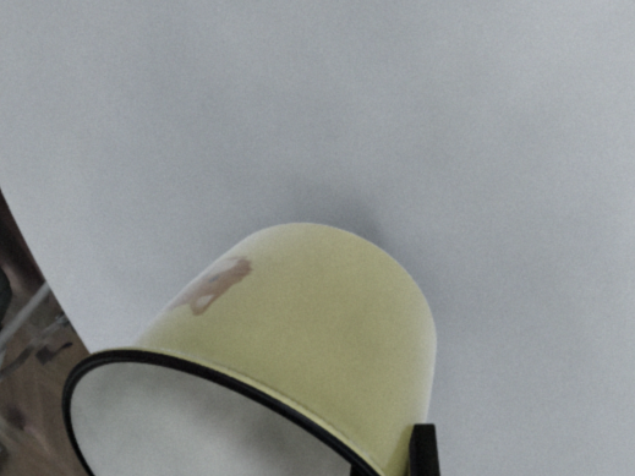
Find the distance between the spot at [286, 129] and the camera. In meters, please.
0.189 meters
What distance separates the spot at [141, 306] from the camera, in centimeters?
25.0 centimeters
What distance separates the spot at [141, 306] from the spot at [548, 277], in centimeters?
19.8 centimeters
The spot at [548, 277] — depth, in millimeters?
180 millimeters
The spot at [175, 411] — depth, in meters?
0.157 meters
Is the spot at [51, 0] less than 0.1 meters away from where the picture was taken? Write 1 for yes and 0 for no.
0
